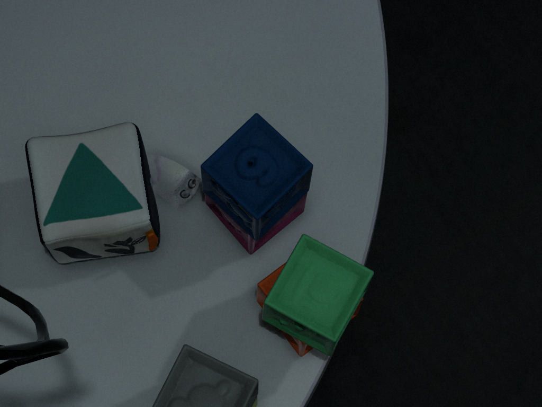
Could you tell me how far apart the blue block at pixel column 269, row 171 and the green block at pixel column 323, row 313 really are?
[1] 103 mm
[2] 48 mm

1

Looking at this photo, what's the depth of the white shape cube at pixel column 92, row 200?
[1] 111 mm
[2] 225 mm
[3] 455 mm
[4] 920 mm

4

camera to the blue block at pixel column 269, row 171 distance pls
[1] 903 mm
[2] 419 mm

1

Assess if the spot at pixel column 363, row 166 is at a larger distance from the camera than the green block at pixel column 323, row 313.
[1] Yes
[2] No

1

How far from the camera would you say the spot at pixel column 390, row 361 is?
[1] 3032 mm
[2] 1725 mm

2

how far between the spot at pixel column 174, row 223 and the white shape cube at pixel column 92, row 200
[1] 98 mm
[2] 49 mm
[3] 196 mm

1

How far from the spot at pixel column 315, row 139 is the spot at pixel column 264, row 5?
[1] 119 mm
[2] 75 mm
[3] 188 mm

1

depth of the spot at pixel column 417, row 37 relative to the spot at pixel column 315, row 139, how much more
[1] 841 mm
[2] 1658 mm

1

